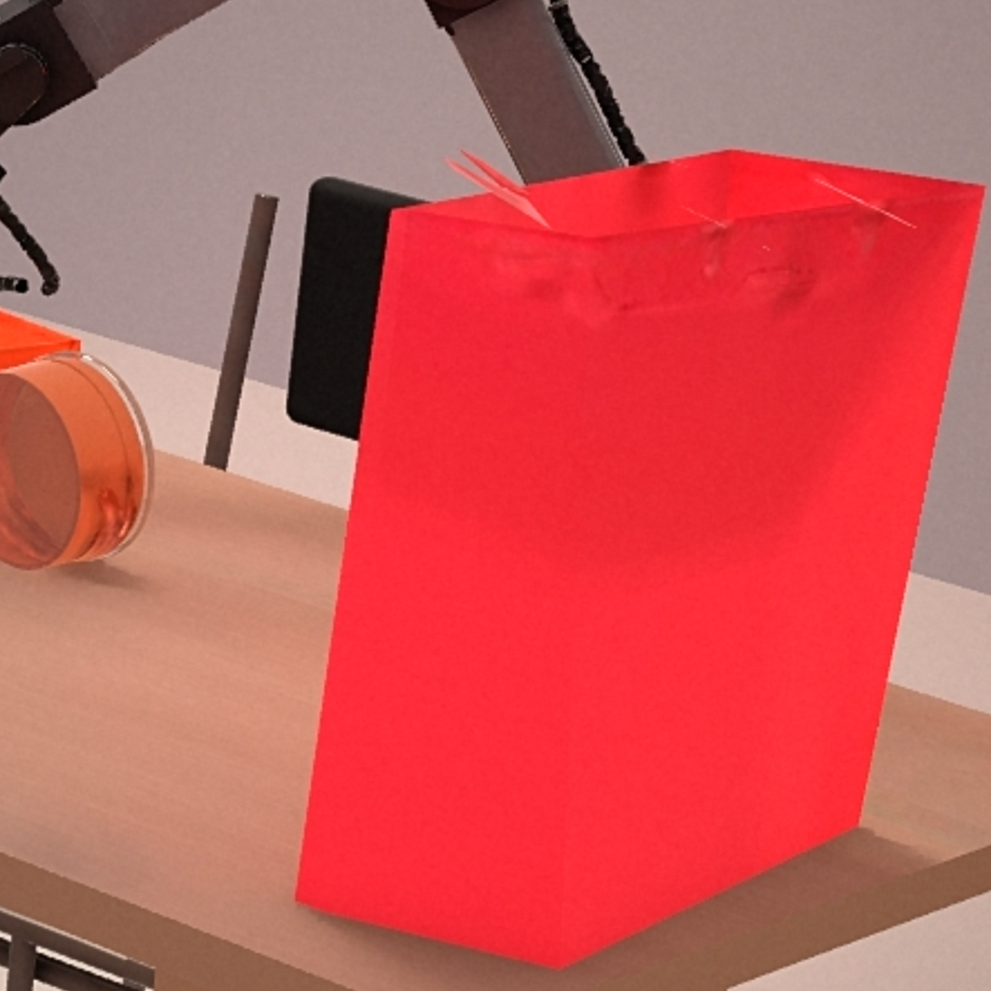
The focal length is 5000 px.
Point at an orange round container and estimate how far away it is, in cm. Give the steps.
Position in the image: (34, 419)
Opposite edges: (14, 367), (73, 561)
Size in pixels = sqrt((73 - 14)^2 + (561 - 367)^2) = 203 px
Physical size ≈ 10.8 cm
Distance from the camera = focal length * physical size / size in pixels = 5000 * 10.8 / 203 = 266.0 cm
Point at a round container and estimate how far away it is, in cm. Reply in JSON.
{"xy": [110, 376], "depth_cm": 265.5}
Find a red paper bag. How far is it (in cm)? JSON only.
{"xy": [591, 365], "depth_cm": 211.1}
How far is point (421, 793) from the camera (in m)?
2.17
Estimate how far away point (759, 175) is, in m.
2.36
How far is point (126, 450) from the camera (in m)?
2.64
